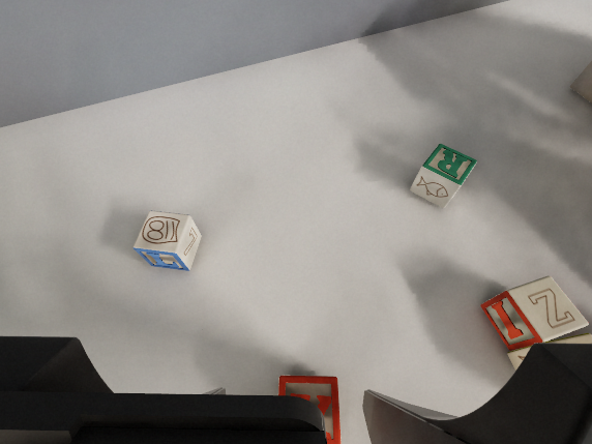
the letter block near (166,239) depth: 19.5 cm
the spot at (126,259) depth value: 22.2 cm
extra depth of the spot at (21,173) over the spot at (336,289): 5.6 cm
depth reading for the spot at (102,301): 20.5 cm
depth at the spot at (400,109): 30.8 cm
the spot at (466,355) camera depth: 18.8 cm
